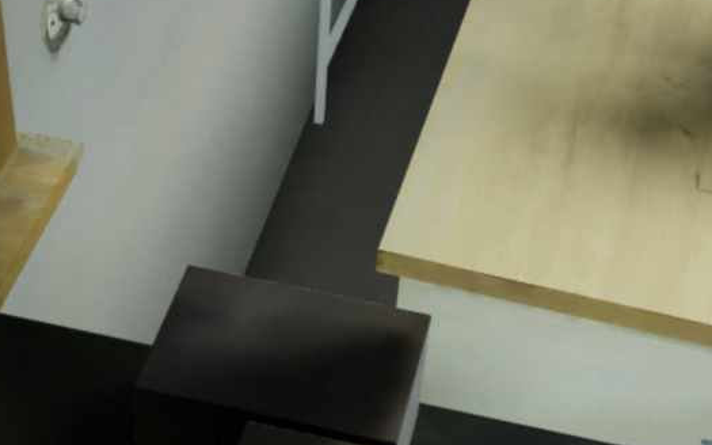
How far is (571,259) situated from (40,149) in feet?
1.519

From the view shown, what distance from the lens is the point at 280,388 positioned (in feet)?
2.600

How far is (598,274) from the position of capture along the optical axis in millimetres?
1324

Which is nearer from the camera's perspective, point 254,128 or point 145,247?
point 145,247

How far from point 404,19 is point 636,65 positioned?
5.359ft

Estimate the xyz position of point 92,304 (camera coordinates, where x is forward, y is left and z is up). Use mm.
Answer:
(1738, 290, -91)

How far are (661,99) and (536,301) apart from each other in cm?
29.9

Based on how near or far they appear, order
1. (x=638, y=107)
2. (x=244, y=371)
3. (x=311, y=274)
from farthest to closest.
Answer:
(x=311, y=274) > (x=638, y=107) > (x=244, y=371)

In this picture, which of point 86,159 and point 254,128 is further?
point 254,128

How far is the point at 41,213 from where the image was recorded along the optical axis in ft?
4.220

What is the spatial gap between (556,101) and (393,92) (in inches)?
58.50

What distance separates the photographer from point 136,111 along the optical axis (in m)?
1.757

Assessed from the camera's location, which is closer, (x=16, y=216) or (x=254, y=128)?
(x=16, y=216)

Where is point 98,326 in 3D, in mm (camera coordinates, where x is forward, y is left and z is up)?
(1777, 291, -117)

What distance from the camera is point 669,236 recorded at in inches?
53.72

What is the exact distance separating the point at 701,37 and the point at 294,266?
1.146 metres

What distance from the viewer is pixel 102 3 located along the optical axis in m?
1.560

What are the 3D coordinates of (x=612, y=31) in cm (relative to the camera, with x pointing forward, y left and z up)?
(158.5, -26.0, 19.4)

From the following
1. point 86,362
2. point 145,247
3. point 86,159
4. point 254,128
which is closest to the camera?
point 86,362

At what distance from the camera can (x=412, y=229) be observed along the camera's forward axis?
135.1cm

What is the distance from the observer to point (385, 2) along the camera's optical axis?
3.190 m

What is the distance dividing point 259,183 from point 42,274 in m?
1.039

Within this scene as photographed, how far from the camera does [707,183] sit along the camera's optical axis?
1.420m
